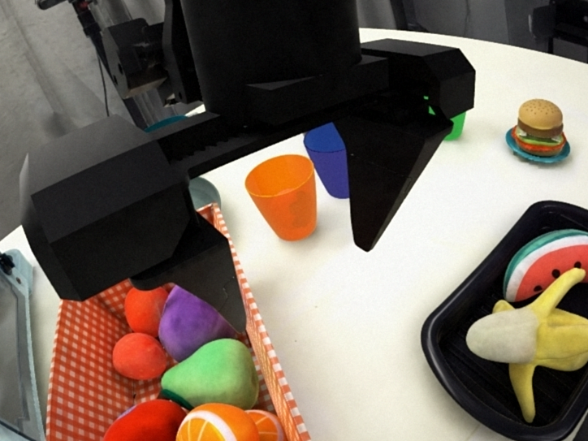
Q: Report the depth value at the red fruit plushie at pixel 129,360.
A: I'd say 300 millimeters.
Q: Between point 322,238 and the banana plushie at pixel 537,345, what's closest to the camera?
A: The banana plushie at pixel 537,345 is the nearer one.
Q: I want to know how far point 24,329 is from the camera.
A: Roughly 367 millimeters from the viewpoint.
